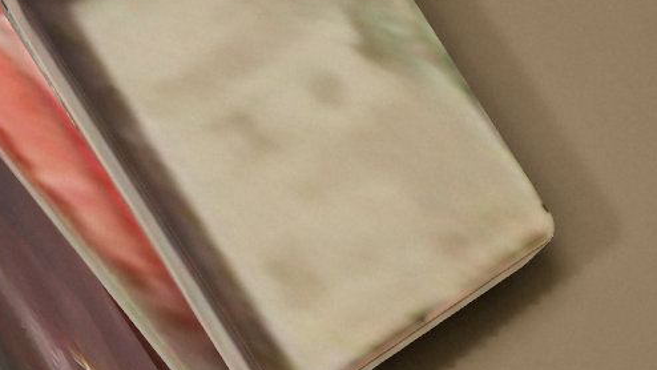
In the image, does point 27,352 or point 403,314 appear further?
point 27,352

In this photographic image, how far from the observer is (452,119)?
320mm

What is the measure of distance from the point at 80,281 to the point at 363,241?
5.6 cm

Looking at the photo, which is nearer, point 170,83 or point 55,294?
point 170,83

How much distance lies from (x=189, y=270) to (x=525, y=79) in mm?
85

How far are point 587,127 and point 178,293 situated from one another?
0.288ft

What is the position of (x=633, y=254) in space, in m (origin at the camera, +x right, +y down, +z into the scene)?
(0.056, 0.013, 0.338)

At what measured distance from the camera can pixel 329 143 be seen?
31.1 centimetres

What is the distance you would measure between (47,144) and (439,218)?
69 mm

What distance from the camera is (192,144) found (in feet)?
1.00

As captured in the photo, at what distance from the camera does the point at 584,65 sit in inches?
13.85

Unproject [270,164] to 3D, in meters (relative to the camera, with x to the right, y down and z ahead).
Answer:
(-0.010, -0.003, 0.307)

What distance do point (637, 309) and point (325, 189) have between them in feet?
0.22

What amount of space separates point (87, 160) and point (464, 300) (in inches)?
2.73

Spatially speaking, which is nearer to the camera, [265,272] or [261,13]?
[265,272]

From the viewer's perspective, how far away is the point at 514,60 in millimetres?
349

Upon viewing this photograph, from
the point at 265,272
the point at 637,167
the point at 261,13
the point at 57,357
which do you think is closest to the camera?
the point at 265,272

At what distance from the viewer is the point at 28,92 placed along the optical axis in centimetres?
31.9

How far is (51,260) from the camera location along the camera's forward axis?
13.30 inches

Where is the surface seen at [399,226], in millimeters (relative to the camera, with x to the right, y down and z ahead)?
(12, 7, 308)

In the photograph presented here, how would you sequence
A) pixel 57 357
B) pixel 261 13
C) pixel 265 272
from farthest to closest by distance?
1. pixel 57 357
2. pixel 261 13
3. pixel 265 272

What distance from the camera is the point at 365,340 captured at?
29.7 cm

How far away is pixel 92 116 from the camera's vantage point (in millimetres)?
306
